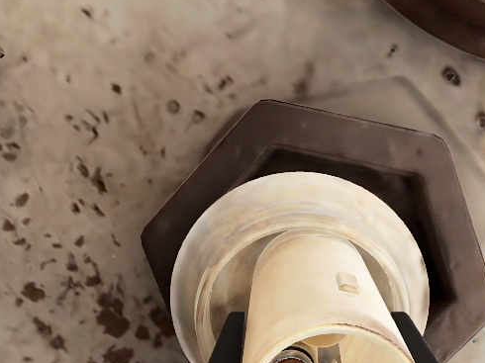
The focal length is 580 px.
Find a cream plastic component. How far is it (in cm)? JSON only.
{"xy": [313, 291], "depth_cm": 10.5}
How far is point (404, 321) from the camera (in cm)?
11.6
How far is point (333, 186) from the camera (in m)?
0.154
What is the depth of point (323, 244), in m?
0.134
